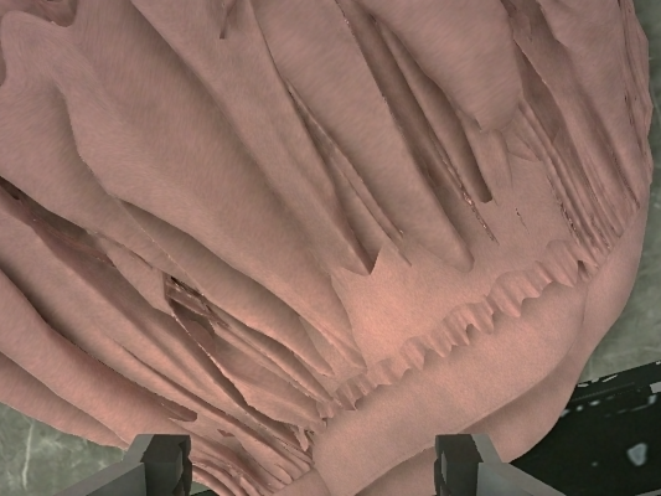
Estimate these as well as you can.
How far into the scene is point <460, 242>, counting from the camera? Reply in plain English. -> Relative to the camera, point <460, 242> sits at a depth of 23.3 cm.
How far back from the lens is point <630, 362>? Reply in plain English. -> Point <630, 362> is at a depth of 27.4 cm.
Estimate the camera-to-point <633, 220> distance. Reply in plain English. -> The camera is separated from point <633, 220> by 23.0 cm.
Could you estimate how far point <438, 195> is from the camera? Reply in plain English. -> Seen from the camera, point <438, 195> lies at a depth of 23.9 cm.
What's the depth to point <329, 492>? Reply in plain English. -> Point <329, 492> appears at a camera distance of 27.2 cm.
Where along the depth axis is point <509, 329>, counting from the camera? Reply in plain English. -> Along the camera's viewing axis, point <509, 329> is 24.1 cm out.
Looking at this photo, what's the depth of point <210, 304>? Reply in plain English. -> In camera coordinates, point <210, 304> has a depth of 25.4 cm.
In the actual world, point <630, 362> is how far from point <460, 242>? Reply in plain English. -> Straight-line distance, point <630, 362> to point <460, 242>: 10.7 cm.
